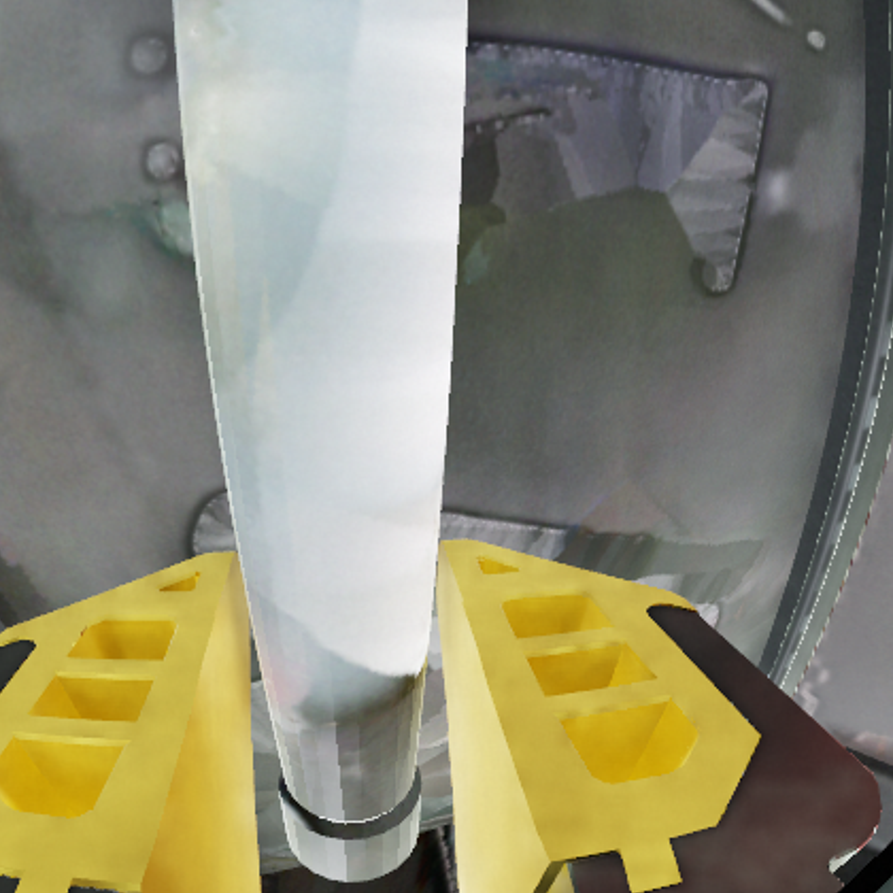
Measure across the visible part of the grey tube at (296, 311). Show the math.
Physical size ~ 2.8 cm
Endpoints: (202, 311), (452, 311)
Size in pixels = 452 - 202 = 250 px
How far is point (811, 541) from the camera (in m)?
0.191
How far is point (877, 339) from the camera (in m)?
0.139
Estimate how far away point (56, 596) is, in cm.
13.6
